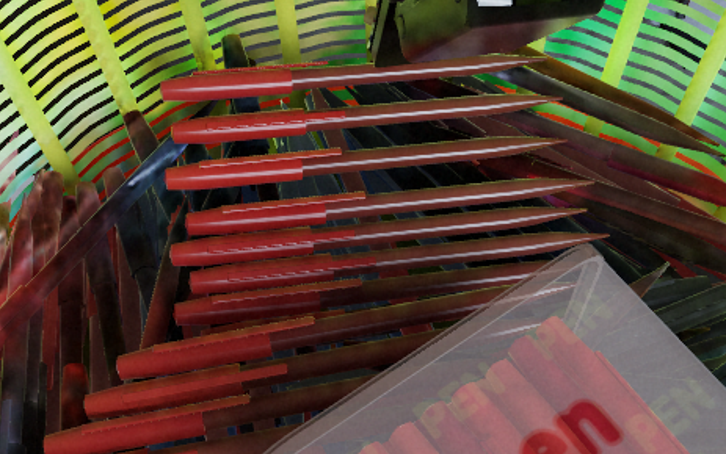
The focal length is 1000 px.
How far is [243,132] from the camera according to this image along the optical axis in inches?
13.47

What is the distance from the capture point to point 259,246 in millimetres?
321

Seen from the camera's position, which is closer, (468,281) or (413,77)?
(468,281)

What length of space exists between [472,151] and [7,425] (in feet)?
0.573

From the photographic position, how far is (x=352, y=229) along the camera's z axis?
1.075 feet

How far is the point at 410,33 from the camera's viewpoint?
0.226 metres

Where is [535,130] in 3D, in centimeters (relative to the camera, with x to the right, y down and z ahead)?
(6.3, -3.5, 36.5)

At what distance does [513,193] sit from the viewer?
0.344 meters

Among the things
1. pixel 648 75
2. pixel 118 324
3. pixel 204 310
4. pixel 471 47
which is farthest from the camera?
pixel 648 75

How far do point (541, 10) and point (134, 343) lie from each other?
0.210 meters

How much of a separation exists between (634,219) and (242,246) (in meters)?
0.141

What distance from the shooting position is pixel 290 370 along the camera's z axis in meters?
0.291

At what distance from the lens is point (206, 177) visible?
0.332 meters

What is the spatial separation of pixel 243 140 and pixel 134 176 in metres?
0.039

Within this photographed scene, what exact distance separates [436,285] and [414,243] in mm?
76

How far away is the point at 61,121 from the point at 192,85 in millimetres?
54

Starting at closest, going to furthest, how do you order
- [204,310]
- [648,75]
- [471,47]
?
[471,47] < [204,310] < [648,75]

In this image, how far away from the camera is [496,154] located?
352mm

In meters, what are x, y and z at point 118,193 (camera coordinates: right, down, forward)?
(-0.082, -0.011, 0.336)

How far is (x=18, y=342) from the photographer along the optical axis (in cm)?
31.3

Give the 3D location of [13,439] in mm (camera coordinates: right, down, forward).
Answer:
(-103, 62, 294)

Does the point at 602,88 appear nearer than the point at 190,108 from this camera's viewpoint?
Yes

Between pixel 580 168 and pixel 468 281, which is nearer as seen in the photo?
pixel 468 281
